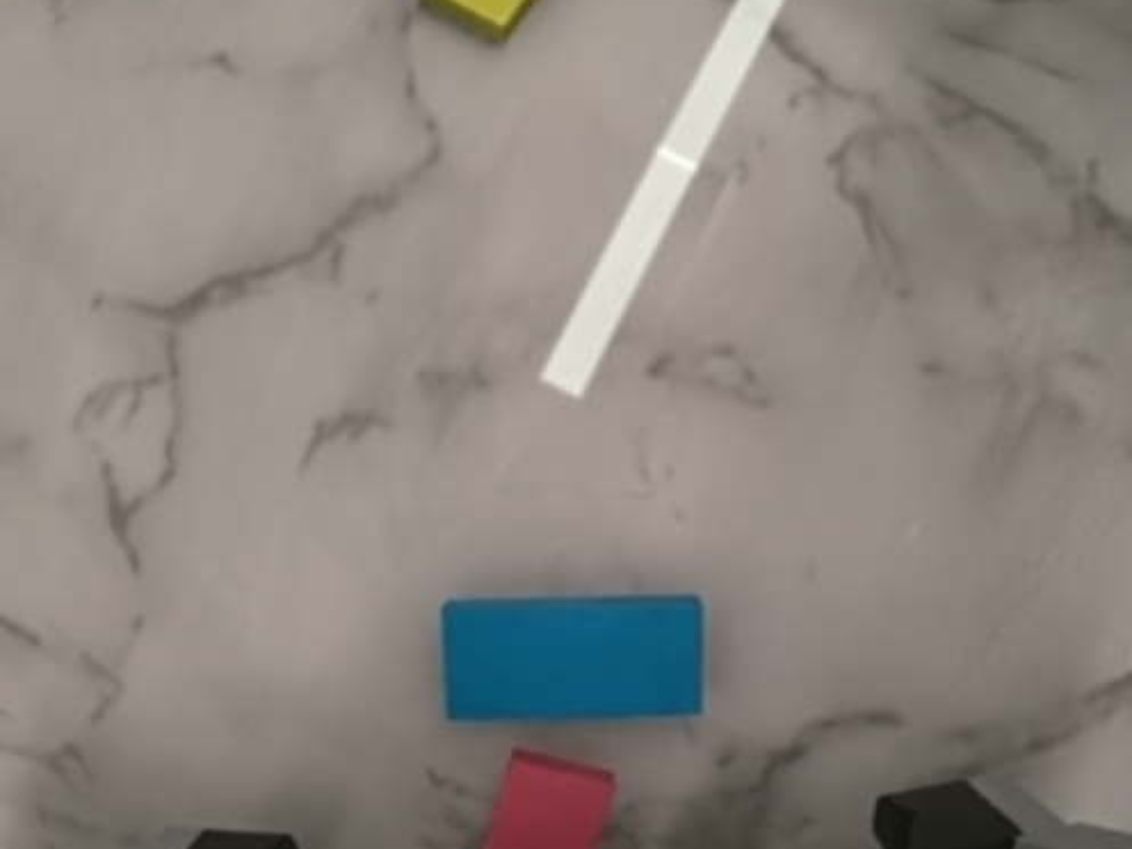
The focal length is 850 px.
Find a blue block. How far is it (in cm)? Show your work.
Position in the image: (580, 662)
Edges: (442, 660), (702, 655)
Size in pixels = √((702 - 442)² + (660 - 655)²) = 260 px
Actual size ≈ 4.3 cm
Distance from the camera = focal length · actual size / size in pixels = 850 · 4.3 / 260 = 14.1 cm
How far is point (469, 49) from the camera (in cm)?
13.7
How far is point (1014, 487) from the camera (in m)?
0.14
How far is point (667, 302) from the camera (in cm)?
14.1
